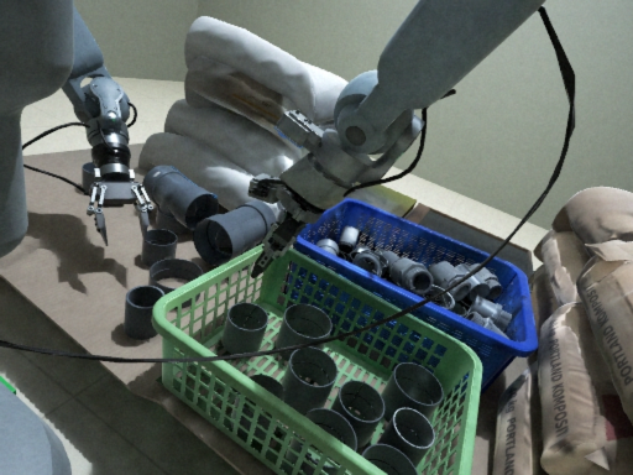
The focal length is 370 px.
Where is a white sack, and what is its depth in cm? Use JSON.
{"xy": [270, 68], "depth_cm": 95.9}
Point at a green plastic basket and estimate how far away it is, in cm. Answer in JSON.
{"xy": [351, 463], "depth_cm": 40.0}
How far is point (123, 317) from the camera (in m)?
0.666
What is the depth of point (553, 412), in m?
0.497
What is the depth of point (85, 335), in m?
0.610
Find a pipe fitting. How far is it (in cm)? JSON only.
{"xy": [408, 273], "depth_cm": 76.3}
